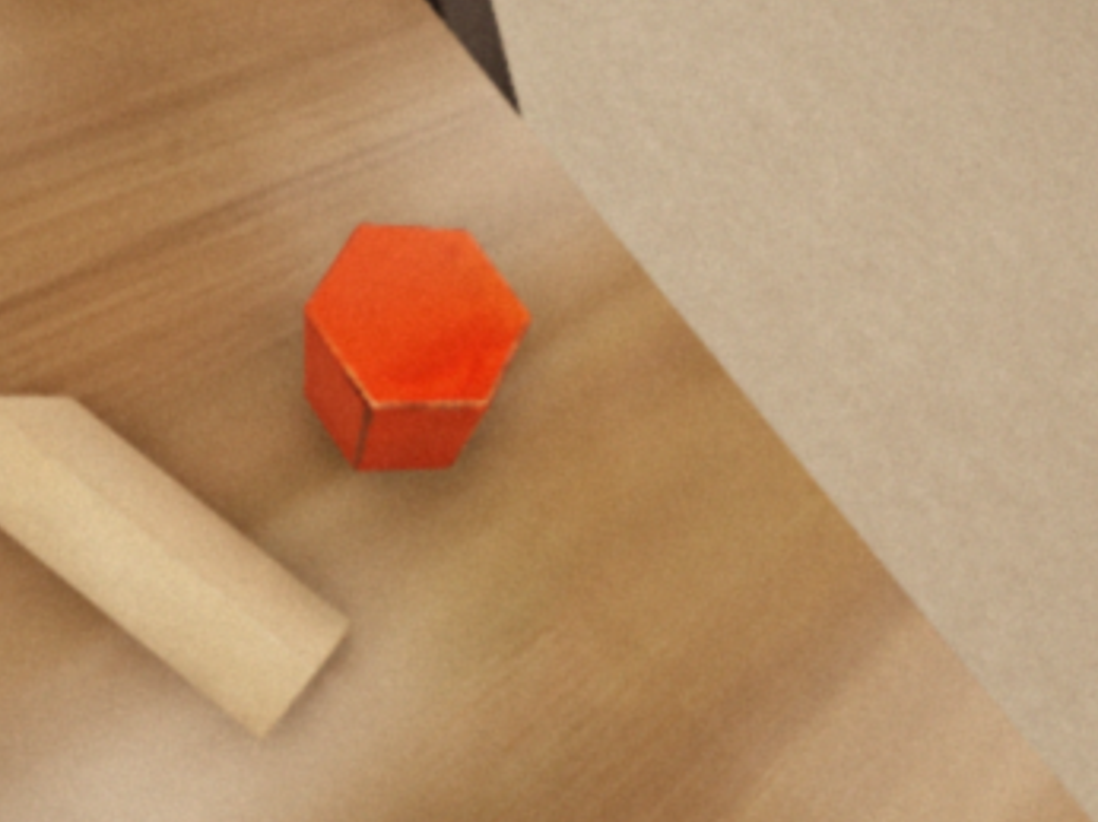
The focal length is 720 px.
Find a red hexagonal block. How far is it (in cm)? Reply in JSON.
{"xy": [382, 382], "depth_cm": 12.4}
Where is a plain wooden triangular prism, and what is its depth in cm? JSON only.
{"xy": [163, 588], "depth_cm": 12.6}
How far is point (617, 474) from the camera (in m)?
0.175
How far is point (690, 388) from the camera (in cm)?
18.9
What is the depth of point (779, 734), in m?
0.161
